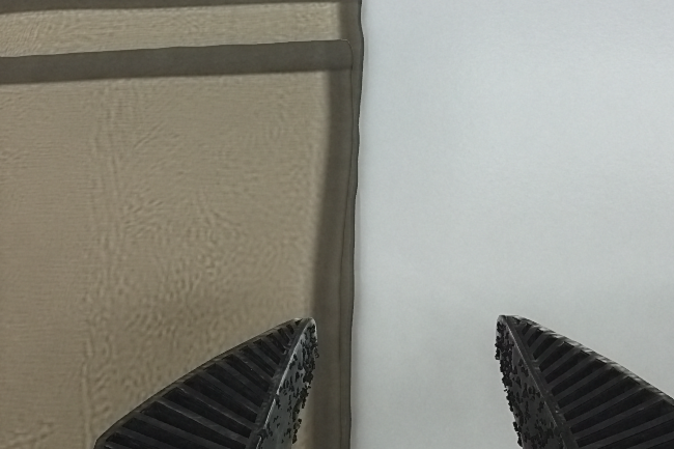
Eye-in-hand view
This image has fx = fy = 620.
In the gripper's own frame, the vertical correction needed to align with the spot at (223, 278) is 3.5 centimeters down.
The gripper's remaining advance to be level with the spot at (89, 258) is 7.6 centimeters.
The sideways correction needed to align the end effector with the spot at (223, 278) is 6.6 centimeters left.
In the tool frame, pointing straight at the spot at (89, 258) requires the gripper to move down.
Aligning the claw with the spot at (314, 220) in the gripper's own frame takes 3.4 centimeters left and 2.2 centimeters down.
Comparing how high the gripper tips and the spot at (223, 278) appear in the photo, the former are lower.
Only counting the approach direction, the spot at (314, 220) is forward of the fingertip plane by 8.7 centimeters.
